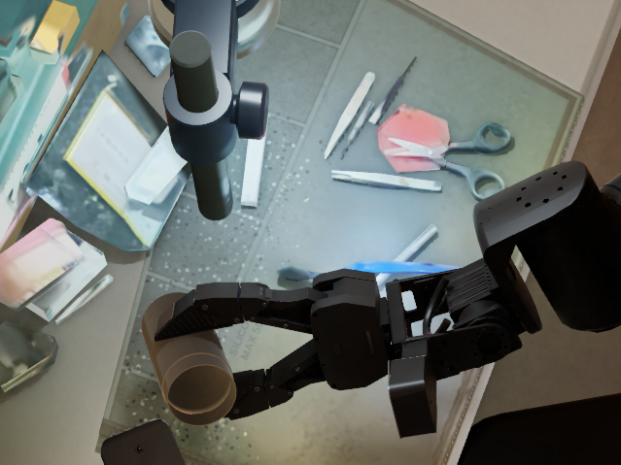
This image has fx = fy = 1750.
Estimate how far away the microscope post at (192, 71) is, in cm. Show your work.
Actual size ≈ 3.1 cm
Edges: (174, 75), (214, 68)
Size in the image = √((214 - 174)² + (75 - 68)²) = 41 px
Distance = focal length · actual size / size in the image = 1750 · 3.1 / 41 = 132.3 cm
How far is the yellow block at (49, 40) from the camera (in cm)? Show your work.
Actual size ≈ 5.6 cm
Edges: (39, 62), (68, 4)
Size in the image = √((68 - 39)² + (62 - 4)²) = 65 px
Distance = focal length · actual size / size in the image = 1750 · 5.6 / 65 = 150.8 cm
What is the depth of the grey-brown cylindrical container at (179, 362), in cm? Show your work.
Actual size ≈ 5.7 cm
Edges: (155, 372), (221, 346)
Size in the image = √((221 - 155)² + (372 - 346)²) = 71 px
Distance = focal length · actual size / size in the image = 1750 · 5.7 / 71 = 140.5 cm
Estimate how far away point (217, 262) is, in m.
1.563
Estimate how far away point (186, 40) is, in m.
1.322
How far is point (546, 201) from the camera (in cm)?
134.5
